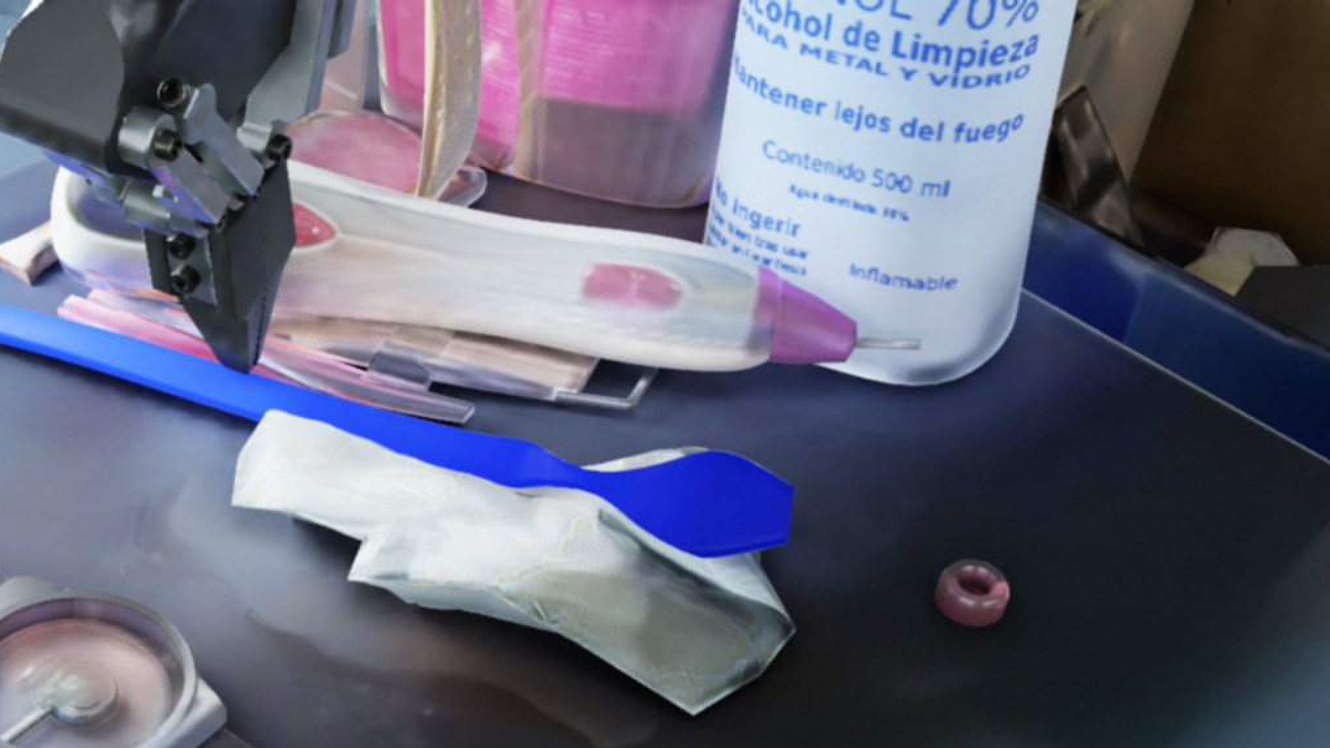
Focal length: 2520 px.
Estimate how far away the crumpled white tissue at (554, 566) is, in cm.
52.1
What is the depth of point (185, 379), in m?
0.545
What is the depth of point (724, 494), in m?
0.517
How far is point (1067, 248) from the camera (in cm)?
66.9
